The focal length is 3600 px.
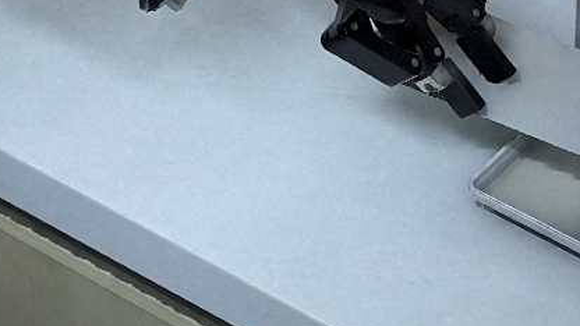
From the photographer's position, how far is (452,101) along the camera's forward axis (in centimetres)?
216.6

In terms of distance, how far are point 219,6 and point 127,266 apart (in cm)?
20.6

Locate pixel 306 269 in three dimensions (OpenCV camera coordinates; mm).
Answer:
(10, 64, 2173)

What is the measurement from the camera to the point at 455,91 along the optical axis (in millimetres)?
2159

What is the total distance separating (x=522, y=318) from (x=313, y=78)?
248 mm

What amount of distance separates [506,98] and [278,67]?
18.9 cm

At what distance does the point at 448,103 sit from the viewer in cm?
217.0

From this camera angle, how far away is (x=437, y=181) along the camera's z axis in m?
2.225

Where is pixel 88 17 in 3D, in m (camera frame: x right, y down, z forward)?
(-0.131, -0.095, 2.345)

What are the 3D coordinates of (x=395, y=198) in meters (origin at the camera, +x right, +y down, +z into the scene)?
(0.065, 0.022, 2.215)

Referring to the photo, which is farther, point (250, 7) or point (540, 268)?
point (250, 7)

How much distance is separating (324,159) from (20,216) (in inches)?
8.90

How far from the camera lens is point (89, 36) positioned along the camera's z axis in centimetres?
233.1

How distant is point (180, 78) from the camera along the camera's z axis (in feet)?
7.544

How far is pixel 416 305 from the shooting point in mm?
2149

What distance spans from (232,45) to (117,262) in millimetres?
158

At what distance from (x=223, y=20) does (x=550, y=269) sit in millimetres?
306

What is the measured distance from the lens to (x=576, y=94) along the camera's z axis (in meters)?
2.179

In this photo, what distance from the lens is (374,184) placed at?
7.299ft
